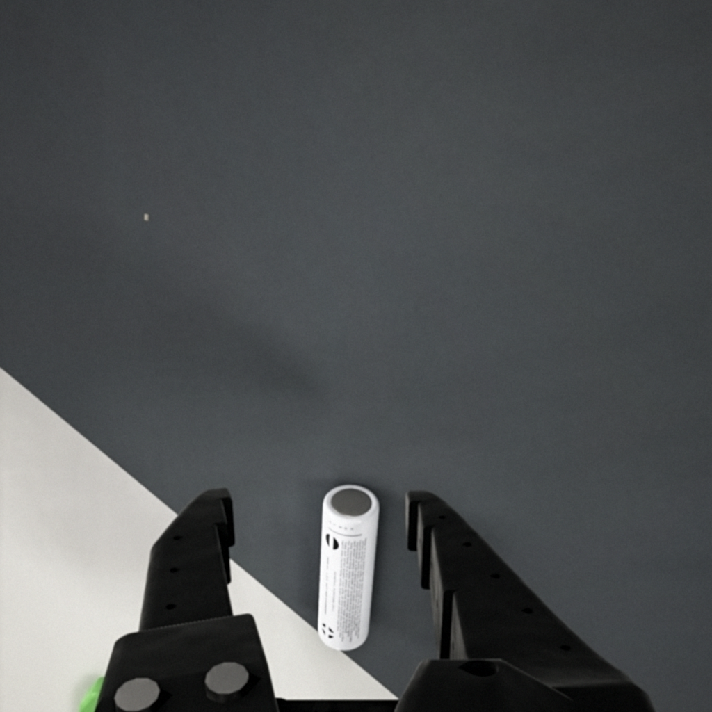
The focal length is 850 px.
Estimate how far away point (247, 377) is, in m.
0.211
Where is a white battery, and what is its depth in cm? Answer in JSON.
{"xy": [350, 542], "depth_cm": 21.4}
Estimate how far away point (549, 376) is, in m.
0.195
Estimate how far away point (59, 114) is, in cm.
18.4
